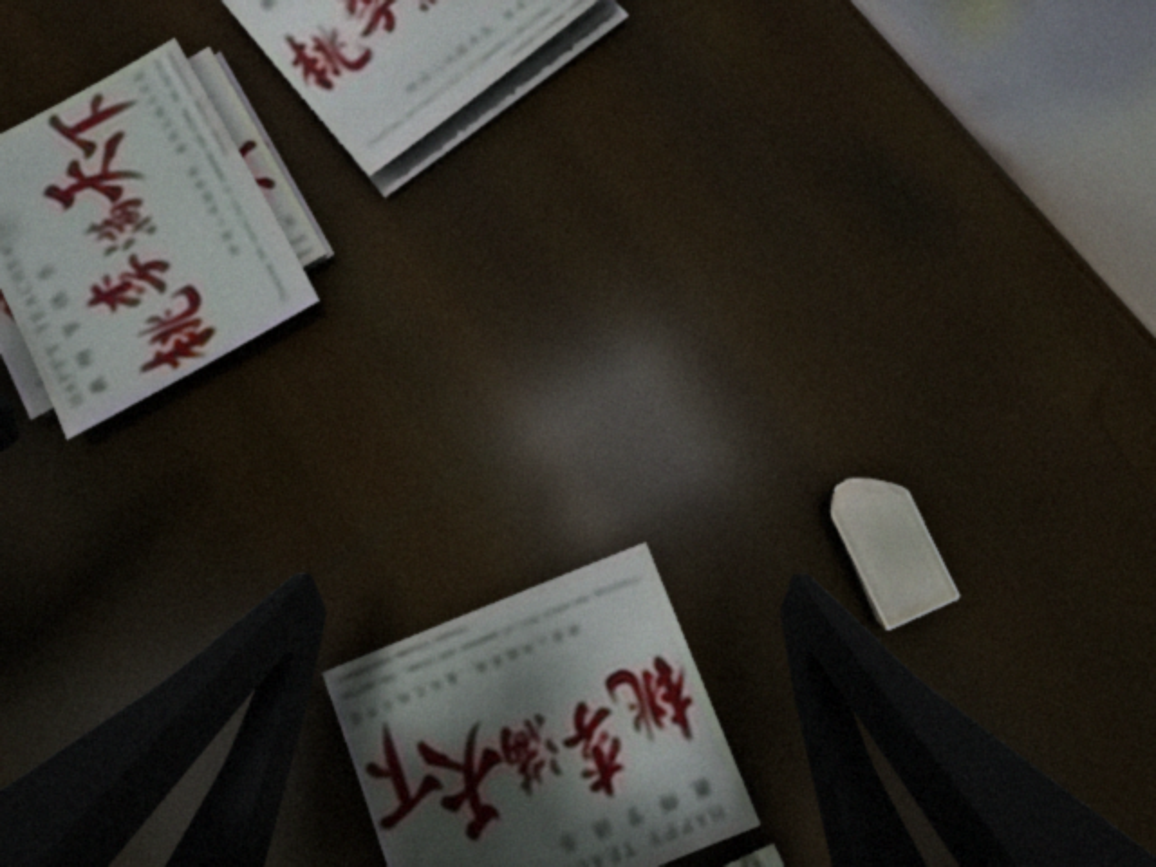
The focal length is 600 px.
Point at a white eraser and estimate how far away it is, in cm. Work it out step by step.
Location: (884, 528)
Edges: (858, 477), (921, 615)
Span in the image = sqrt((921 - 858)^2 + (615 - 477)^2) = 152 px
True span ≈ 4.5 cm
Depth = focal length * true span / span in the image = 600 * 4.5 / 152 = 17.8 cm
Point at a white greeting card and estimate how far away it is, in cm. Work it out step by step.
Location: (604, 754)
Edges: (372, 816), (702, 683)
Span in the image = sqrt((702 - 372)^2 + (816 - 683)^2) = 356 px
True span ≈ 11.0 cm
Depth = focal length * true span / span in the image = 600 * 11.0 / 356 = 18.5 cm
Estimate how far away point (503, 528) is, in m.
0.197
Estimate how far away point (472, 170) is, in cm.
21.3
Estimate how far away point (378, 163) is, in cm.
20.0
